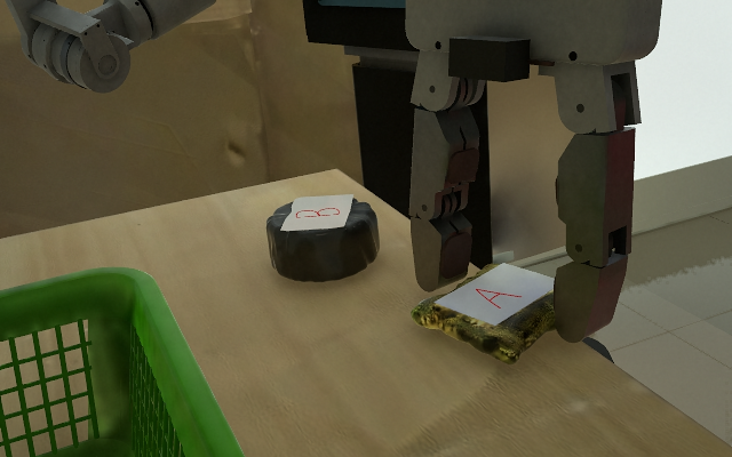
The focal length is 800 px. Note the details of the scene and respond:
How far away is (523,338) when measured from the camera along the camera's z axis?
48.4 centimetres

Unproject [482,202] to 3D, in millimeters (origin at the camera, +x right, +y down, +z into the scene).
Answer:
(170, -38, 1164)

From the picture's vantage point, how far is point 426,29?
502 mm

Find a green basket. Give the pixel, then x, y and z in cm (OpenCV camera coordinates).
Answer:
(164, 389), at (-8.6, 6.9, 34.2)

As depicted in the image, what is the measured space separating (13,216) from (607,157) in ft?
4.716

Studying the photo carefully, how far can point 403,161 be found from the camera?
1.095 m

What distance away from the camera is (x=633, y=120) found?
44.9 centimetres

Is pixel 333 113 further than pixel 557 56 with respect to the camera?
Yes

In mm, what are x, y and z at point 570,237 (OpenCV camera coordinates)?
(118, 5, 462)

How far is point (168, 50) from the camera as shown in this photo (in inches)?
62.06

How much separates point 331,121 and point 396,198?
74.5cm

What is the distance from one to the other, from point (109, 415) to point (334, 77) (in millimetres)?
1444

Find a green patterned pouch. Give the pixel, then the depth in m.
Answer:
[509,295], 0.521 m

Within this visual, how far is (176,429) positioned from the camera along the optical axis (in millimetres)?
320

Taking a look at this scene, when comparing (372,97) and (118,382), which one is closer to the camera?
(118,382)

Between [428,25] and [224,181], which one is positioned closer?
[428,25]

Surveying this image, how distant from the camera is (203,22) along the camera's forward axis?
158.0cm

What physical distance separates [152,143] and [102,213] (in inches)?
7.32

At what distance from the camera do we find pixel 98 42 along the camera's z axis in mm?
1097
